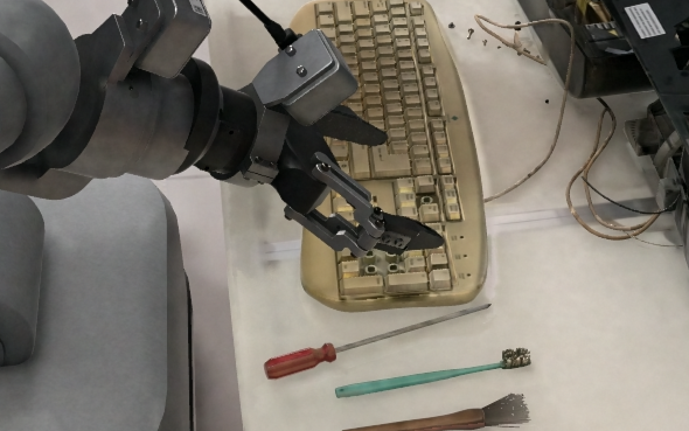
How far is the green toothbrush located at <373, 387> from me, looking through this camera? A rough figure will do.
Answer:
109 cm
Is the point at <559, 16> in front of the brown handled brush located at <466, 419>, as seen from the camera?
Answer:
no
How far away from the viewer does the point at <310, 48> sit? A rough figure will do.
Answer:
78 cm
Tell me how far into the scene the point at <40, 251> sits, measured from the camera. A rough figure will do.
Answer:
152 cm
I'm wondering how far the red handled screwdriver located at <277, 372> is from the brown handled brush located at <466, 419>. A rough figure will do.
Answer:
16 cm
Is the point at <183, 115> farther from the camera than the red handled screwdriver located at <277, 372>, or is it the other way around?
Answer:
the red handled screwdriver located at <277, 372>
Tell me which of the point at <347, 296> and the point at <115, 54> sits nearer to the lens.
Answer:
the point at <115, 54>
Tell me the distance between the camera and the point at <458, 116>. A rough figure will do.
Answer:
131 cm
